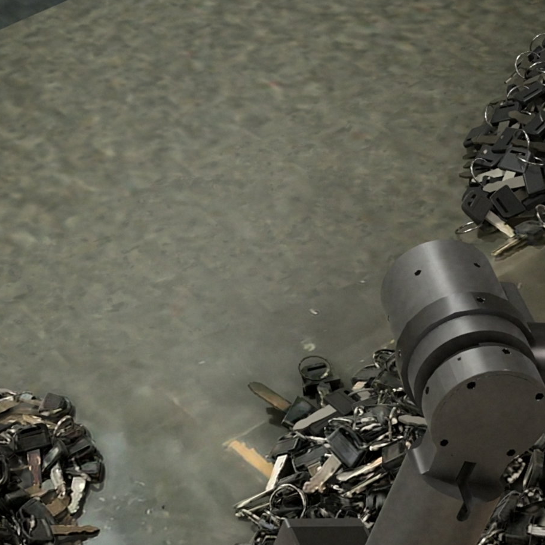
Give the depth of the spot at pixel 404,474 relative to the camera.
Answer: 63.3 cm
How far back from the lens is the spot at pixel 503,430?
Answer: 61.6 cm
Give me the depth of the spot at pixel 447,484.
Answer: 62.4 cm
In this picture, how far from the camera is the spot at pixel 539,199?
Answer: 117.6 cm
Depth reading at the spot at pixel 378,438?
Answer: 93.0 cm
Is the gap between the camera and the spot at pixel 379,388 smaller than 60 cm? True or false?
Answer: false
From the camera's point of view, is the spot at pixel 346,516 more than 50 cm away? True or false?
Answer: true
